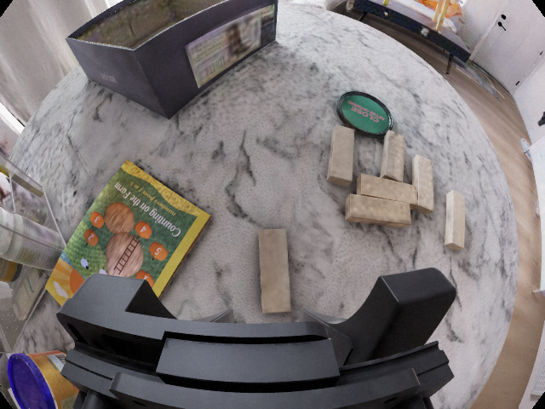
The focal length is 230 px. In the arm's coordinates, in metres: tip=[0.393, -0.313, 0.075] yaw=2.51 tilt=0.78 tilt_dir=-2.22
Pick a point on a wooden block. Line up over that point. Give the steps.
Wooden block: at (272, 281)
Spot straight below the gripper: (265, 308)
Error right in the image ~ 0.007 m
Error up in the image ~ 0.024 m
Image right, in the arm's axes = (cos(yaw), sin(yaw)) = (cos(2.51), sin(2.51)) = (-0.807, 0.590)
Image up, in the arm's axes = (-sin(yaw), cos(yaw)) = (-0.590, -0.807)
Move = error right * image right + error up * image up = 0.007 * (-0.807, 0.590) + 0.024 * (-0.590, -0.807) = (-0.020, -0.015) m
Goal = tip + move = (0.393, -0.313) + (-0.020, -0.015) = (0.373, -0.328) m
Length of the move = sqrt((-0.020)**2 + (-0.015)**2) = 0.025 m
Lined up already (within 0.02 m)? 0.025 >= 0.02, so no
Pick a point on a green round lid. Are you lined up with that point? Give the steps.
Green round lid: at (375, 114)
Spot straight below the gripper: (265, 308)
Error right in the image ~ 0.161 m
Error up in the image ~ 0.235 m
Image right, in the arm's axes = (cos(yaw), sin(yaw)) = (cos(2.51), sin(2.51)) = (-0.807, 0.590)
Image up, in the arm's axes = (-sin(yaw), cos(yaw)) = (-0.590, -0.807)
Move = error right * image right + error up * image up = 0.161 * (-0.807, 0.590) + 0.235 * (-0.590, -0.807) = (-0.269, -0.095) m
Goal = tip + move = (0.393, -0.313) + (-0.269, -0.095) = (0.124, -0.408) m
Length of the move = sqrt((-0.269)**2 + (-0.095)**2) = 0.285 m
Lined up (within 0.02 m)? 0.285 >= 0.02, so no
